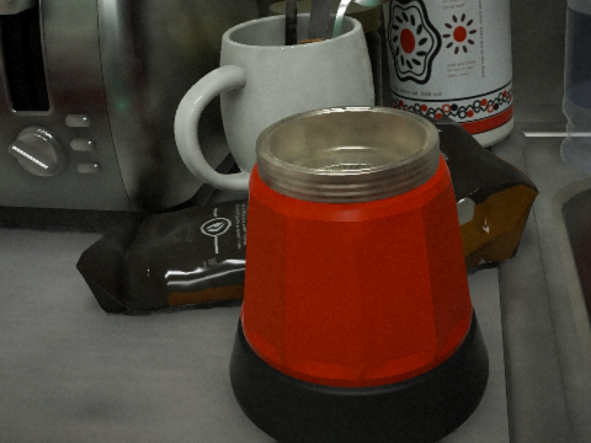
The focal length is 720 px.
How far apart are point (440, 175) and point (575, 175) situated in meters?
0.25

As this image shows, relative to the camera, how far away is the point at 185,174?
44.7cm

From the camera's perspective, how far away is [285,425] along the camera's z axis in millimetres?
287

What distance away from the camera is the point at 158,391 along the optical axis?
32.7 centimetres

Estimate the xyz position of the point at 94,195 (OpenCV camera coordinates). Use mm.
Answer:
(-125, -16, 445)

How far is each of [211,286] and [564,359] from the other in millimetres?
174

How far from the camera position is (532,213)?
1.436 ft

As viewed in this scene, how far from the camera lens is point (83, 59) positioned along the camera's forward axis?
1.324 ft

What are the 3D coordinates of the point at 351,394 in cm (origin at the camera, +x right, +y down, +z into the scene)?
(2.1, 6.6, 27.4)

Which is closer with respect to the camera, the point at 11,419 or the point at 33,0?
the point at 11,419

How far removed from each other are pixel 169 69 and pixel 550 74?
12.97 inches

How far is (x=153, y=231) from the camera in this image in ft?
1.38

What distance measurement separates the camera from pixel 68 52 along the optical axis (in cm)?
40.5

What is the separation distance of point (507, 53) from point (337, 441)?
0.33m

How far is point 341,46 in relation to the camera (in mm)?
412

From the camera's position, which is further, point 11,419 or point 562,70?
point 562,70

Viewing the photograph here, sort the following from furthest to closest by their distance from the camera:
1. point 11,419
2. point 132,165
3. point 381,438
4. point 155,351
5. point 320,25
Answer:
point 320,25 > point 132,165 > point 155,351 > point 11,419 > point 381,438
